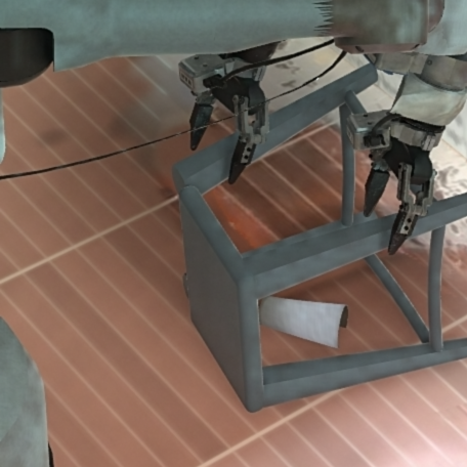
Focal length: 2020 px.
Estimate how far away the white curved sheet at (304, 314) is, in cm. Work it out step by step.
Actual size ≈ 11.4 cm
Edges: (261, 302), (344, 327)
Apparent size = √((344 - 261)² + (327 - 302)²) = 87 px
Depth = focal length · actual size / apparent size = 2020 · 11.4 / 87 = 264.7 cm
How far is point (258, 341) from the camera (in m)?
2.363
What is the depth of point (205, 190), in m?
2.433
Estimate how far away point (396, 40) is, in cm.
185.0
